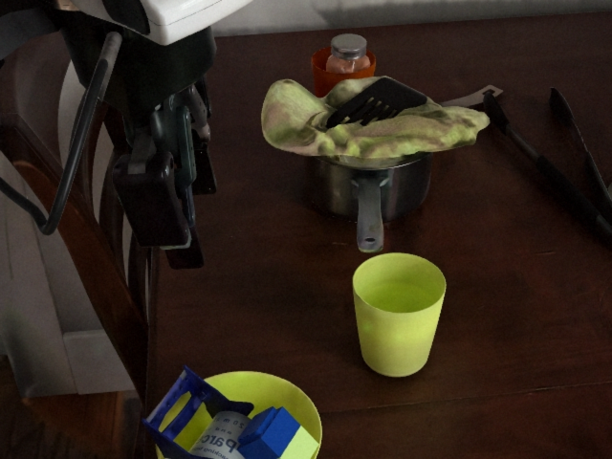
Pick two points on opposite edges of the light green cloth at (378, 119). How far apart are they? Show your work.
True size ≈ 22.6 cm
Edges: (262, 124), (487, 116)
Size in the image = √((487 − 262)² + (124 − 116)²) = 225 px
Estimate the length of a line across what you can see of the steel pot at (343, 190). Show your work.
True size ≈ 11.6 cm
Edges: (315, 205), (424, 200)
Size in the image = √((424 − 315)² + (205 − 200)²) = 109 px
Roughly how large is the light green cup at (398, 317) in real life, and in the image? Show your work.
True size ≈ 10.4 cm
Edges: (398, 252), (398, 376)
Size in the image = 376 − 252 = 124 px
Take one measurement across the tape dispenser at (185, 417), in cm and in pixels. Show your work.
True size ≈ 6.3 cm
Edges: (158, 402), (236, 447)
Size in the image = √((236 − 158)² + (447 − 402)²) = 90 px
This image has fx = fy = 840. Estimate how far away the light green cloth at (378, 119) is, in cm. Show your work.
Distance from the camera = focal length × true size / size in the image = 840 × 22.6 / 225 = 84.4 cm
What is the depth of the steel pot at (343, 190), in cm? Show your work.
Distance from the camera = focal length × true size / size in the image = 840 × 11.6 / 109 = 89.4 cm
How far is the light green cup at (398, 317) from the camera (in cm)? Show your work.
Distance from the camera = focal length × true size / size in the image = 840 × 10.4 / 124 = 70.5 cm
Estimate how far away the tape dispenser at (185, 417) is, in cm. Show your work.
Distance from the camera = focal length × true size / size in the image = 840 × 6.3 / 90 = 58.8 cm
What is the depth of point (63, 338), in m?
1.613
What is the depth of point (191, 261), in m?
0.508
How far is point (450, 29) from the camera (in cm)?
126.9
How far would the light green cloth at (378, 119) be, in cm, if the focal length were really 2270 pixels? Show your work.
Distance from the camera = focal length × true size / size in the image = 2270 × 22.6 / 225 = 228.0 cm
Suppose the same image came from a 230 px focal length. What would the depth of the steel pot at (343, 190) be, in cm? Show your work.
Distance from the camera = focal length × true size / size in the image = 230 × 11.6 / 109 = 24.5 cm
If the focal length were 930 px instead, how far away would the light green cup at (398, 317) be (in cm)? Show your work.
Distance from the camera = focal length × true size / size in the image = 930 × 10.4 / 124 = 78.0 cm
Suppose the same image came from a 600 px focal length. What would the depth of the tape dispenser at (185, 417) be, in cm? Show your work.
Distance from the camera = focal length × true size / size in the image = 600 × 6.3 / 90 = 42.0 cm
